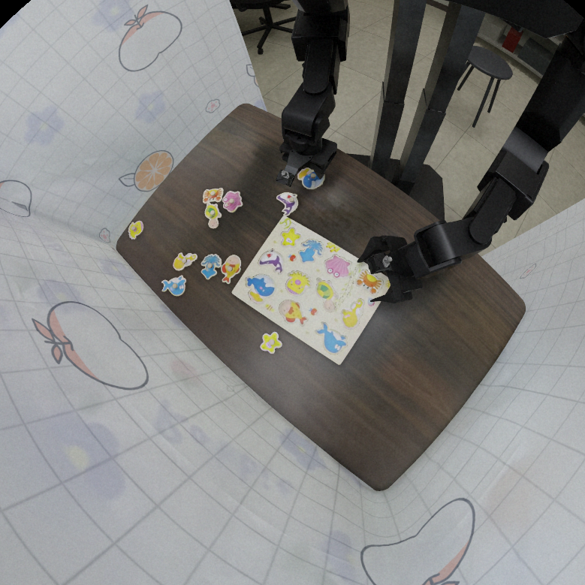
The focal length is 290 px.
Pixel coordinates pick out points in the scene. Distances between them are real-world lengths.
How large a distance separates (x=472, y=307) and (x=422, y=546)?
51.5 cm

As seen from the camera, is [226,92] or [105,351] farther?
[226,92]

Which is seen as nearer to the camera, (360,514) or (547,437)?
(547,437)

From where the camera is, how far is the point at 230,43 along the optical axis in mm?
717

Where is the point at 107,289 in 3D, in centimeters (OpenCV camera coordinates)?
(-40.2, -1.5, 53.4)

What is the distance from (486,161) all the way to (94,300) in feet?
6.544

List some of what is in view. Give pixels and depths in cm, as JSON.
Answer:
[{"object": "cream wooden puzzle board", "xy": [330, 318], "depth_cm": 62.0}]

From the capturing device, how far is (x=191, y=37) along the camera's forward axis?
0.587 metres

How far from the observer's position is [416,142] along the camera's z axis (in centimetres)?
60.5

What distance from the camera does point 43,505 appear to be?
0.383ft

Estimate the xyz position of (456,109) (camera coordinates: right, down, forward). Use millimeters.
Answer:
(1088, -1272, 1449)

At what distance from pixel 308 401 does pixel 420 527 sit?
0.360 meters

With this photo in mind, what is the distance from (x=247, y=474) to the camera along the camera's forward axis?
0.351 meters

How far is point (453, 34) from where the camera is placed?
0.932ft

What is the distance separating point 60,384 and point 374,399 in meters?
0.581

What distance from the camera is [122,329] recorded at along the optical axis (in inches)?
18.00

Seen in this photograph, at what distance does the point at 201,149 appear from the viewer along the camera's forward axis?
2.471 feet

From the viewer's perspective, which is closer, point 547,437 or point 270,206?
point 547,437
